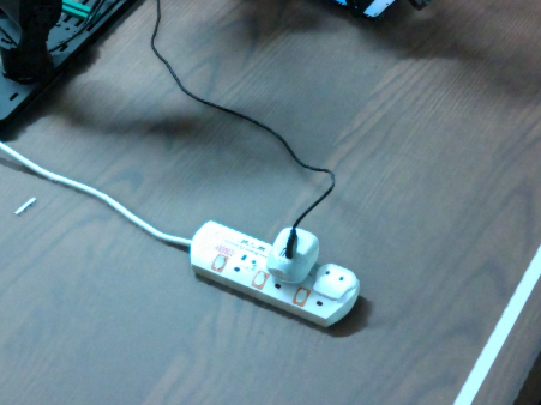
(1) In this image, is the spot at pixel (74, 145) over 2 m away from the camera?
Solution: Nope
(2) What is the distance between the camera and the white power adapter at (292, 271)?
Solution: Looking through the camera, the white power adapter at (292, 271) is about 1.36 m away.
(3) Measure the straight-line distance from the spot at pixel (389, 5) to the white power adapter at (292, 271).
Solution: The actual distance between the spot at pixel (389, 5) and the white power adapter at (292, 271) is close to 0.52 m.
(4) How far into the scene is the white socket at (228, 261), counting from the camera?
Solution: The depth at the white socket at (228, 261) is 1.41 m.
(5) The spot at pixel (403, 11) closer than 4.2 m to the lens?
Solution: Yep
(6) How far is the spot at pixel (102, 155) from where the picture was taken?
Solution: The depth of the spot at pixel (102, 155) is 1.57 m.
